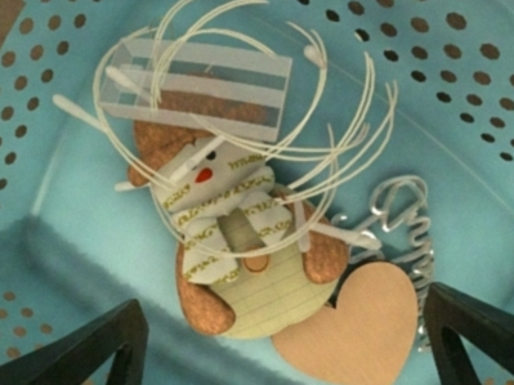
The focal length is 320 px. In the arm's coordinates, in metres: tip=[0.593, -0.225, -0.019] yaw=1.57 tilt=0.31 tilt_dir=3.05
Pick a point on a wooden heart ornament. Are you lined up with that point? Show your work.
Wooden heart ornament: pixel (354, 334)
Where the gripper would land: (281, 273)
Error right in the picture ≈ 0.035 m
Error up in the picture ≈ -0.040 m
Picture right, in the arm's axes = (cos(yaw), sin(yaw)) = (cos(1.57), sin(1.57)) = (0.001, 1.000)
Picture up, in the arm's axes = (-sin(yaw), cos(yaw)) = (-1.000, 0.001)
Move = error right × picture right + error up × picture up = 0.035 × (0.001, 1.000) + (-0.040) × (-1.000, 0.001) = (0.040, 0.035) m
Target = tip + move = (0.593, -0.225) + (0.040, 0.035) = (0.633, -0.190) m
Distance to move = √(0.040² + 0.035²) = 0.053 m
Lined up (within 0.02 m)? 0.053 ≥ 0.02, so no
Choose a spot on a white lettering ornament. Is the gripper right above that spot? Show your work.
White lettering ornament: pixel (411, 219)
Where the gripper would land: (281, 273)
Error right in the picture ≈ 0.064 m
Error up in the picture ≈ 0.016 m
Picture right, in the arm's axes = (cos(yaw), sin(yaw)) = (cos(1.57), sin(1.57)) = (0.001, 1.000)
Picture up, in the arm's axes = (-sin(yaw), cos(yaw)) = (-1.000, 0.001)
Move = error right × picture right + error up × picture up = 0.064 × (0.001, 1.000) + 0.016 × (-1.000, 0.001) = (-0.016, 0.064) m
Target = tip + move = (0.593, -0.225) + (-0.016, 0.064) = (0.577, -0.161) m
Distance to move = √((-0.016)² + 0.064²) = 0.066 m
Lined up (within 0.02 m)? 0.066 ≥ 0.02, so no
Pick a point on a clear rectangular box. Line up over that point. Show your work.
Clear rectangular box: pixel (190, 92)
Where the gripper would land: (281, 273)
Error right in the picture ≈ -0.029 m
Error up in the picture ≈ 0.074 m
Picture right, in the arm's axes = (cos(yaw), sin(yaw)) = (cos(1.57), sin(1.57)) = (0.001, 1.000)
Picture up, in the arm's axes = (-sin(yaw), cos(yaw)) = (-1.000, 0.001)
Move = error right × picture right + error up × picture up = -0.029 × (0.001, 1.000) + 0.074 × (-1.000, 0.001) = (-0.074, -0.029) m
Target = tip + move = (0.593, -0.225) + (-0.074, -0.029) = (0.519, -0.254) m
Distance to move = √((-0.074)² + (-0.029)²) = 0.079 m
Lined up before the move (within 0.02 m)? 0.079 ≥ 0.02, so no
